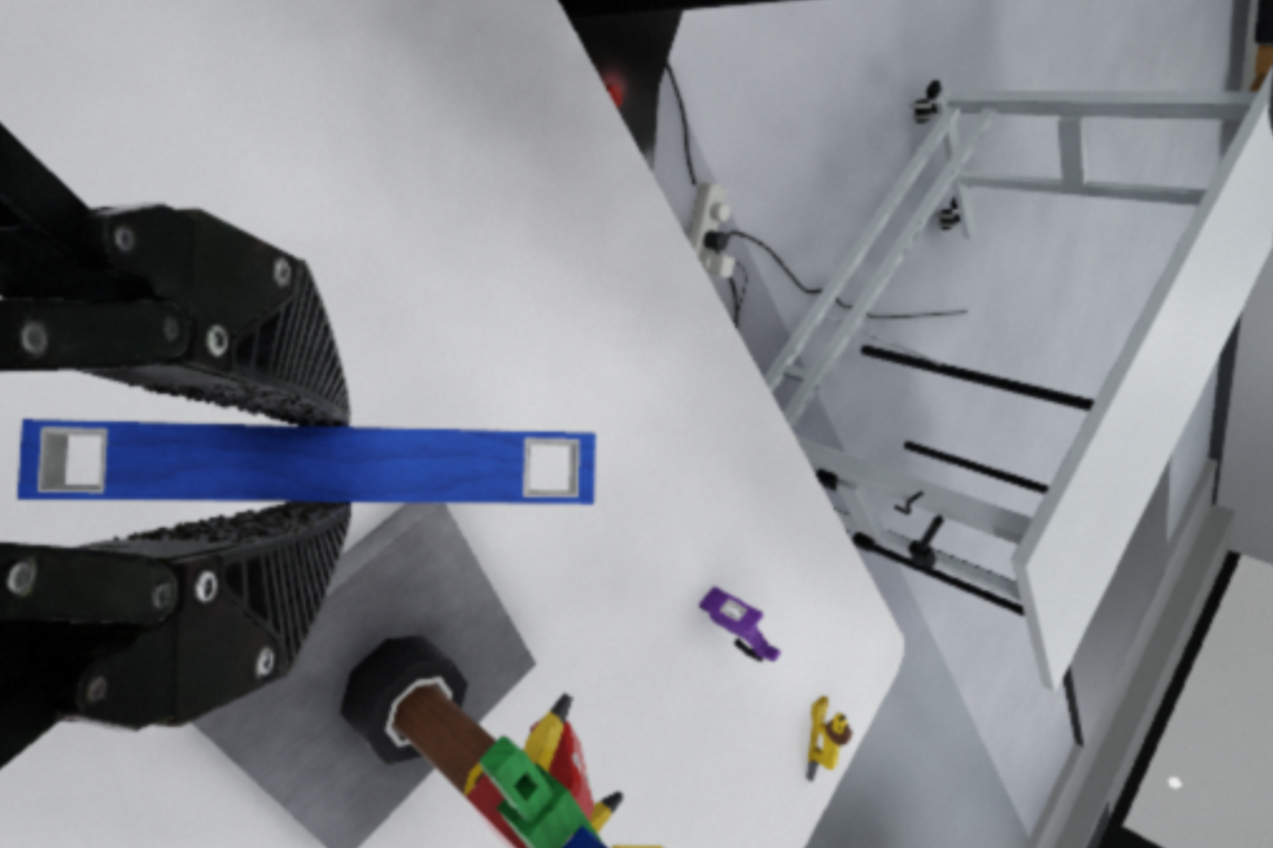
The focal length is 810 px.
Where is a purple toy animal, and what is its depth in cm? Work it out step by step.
Pixel: (713, 601)
Opposite edges: (709, 589), (777, 657)
Size in the image = √((777 − 709)² + (657 − 589)²) = 96 px
Actual size ≈ 6.2 cm
Depth = focal length × actual size ÷ size in the image = 810 × 6.2 ÷ 96 = 52.3 cm
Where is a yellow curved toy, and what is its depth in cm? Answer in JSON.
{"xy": [546, 738], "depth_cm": 27.9}
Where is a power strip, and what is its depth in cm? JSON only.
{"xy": [711, 198], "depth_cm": 156.9}
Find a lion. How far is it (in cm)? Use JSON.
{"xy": [839, 730], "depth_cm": 71.6}
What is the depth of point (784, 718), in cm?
69.4
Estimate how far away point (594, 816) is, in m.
0.315
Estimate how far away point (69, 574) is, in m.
0.099
